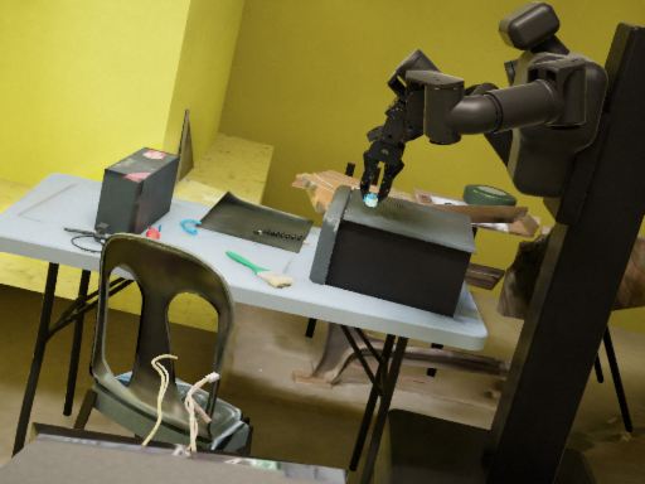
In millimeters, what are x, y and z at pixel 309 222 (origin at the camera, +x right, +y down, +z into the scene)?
(-37, -55, 2884)

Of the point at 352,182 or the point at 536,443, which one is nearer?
the point at 536,443

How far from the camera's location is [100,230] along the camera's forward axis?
2374 mm

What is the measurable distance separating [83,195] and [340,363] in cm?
133.0

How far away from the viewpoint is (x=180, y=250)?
6.325ft

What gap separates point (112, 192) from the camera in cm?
239.9

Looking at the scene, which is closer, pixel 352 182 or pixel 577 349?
pixel 577 349

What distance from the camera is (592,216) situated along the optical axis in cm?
239.8

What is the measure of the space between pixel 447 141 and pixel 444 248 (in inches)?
16.44

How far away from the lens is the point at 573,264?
7.983ft

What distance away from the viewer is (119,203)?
2404 mm

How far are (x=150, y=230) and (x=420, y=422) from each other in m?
0.96

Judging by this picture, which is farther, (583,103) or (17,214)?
(17,214)

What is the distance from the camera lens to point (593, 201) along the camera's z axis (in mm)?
2388

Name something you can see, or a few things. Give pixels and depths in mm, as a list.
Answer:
- black computer case (415,261): 2405 mm
- dark grey mat (238,212): 2836 mm
- paint brush (272,277): 2359 mm

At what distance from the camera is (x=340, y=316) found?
2340 mm

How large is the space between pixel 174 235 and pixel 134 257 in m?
0.54

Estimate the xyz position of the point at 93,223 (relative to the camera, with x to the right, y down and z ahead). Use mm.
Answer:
(-550, -44, 2475)
